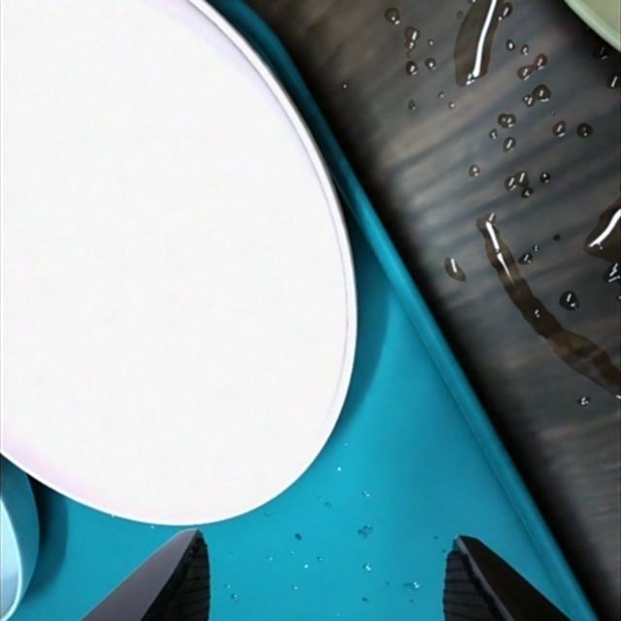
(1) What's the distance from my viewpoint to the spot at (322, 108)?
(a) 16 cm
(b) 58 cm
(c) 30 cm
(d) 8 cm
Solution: (a) 16 cm
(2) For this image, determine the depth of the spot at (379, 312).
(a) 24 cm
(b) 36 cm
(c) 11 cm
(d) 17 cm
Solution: (d) 17 cm
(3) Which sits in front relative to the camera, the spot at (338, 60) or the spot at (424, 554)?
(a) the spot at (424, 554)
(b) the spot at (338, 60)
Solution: (b) the spot at (338, 60)
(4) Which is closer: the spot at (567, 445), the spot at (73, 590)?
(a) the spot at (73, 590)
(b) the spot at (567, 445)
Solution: (b) the spot at (567, 445)
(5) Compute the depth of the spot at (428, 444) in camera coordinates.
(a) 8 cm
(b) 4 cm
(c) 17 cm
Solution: (c) 17 cm
